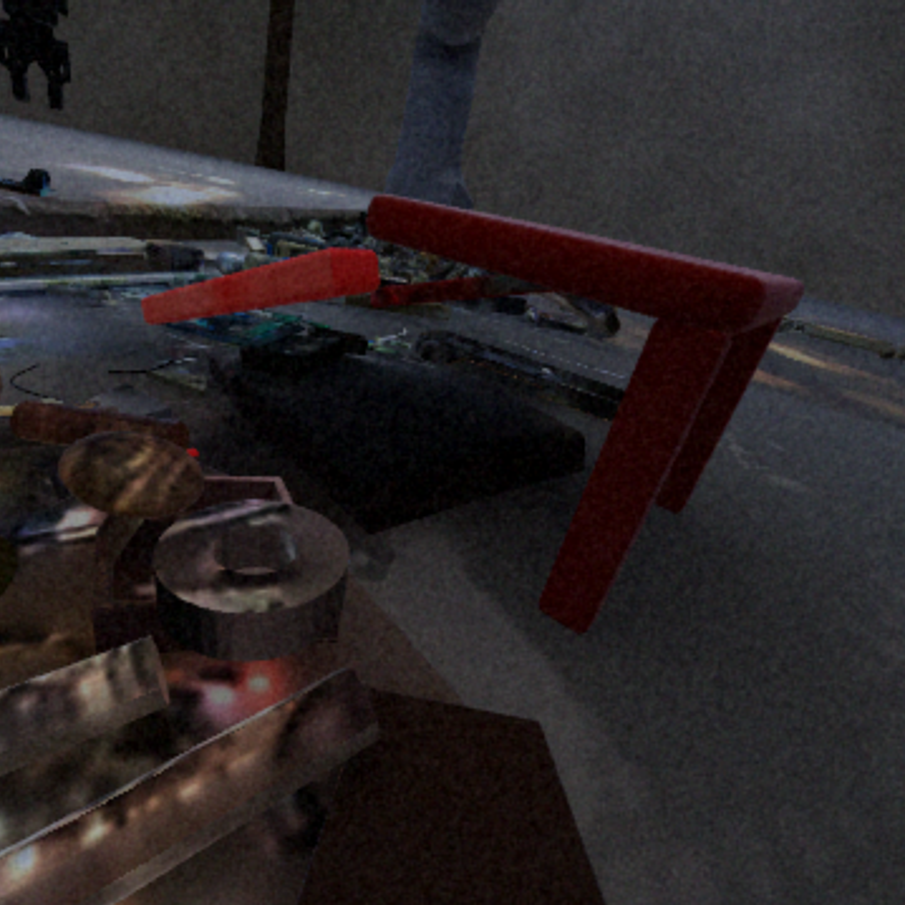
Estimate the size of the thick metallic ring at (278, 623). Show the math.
Physical span: about 4.9 cm
Edge pixels: (153, 581), (347, 581)
Span in the image = 347 - 153 = 194 px
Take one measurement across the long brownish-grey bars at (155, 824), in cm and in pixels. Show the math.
Physical span: about 1.7 cm
Edge pixels: (132, 781), (177, 864)
Span in the image = sqrt((177 - 132)^2 + (864 - 781)^2) = 94 px
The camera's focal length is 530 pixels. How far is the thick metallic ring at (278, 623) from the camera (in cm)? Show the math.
Distance = focal length * physical span / span in the image = 530 * 4.9 / 194 = 13.4 cm
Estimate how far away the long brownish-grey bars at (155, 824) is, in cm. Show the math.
Distance = focal length * physical span / span in the image = 530 * 1.7 / 94 = 9.6 cm
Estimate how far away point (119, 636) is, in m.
0.15
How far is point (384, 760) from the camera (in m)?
0.13
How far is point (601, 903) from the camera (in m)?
0.10
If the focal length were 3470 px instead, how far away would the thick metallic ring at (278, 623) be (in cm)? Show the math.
Distance = focal length * physical span / span in the image = 3470 * 4.9 / 194 = 87.6 cm
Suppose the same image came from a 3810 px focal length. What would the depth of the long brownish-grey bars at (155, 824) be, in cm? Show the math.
Distance = focal length * physical span / span in the image = 3810 * 1.7 / 94 = 68.9 cm
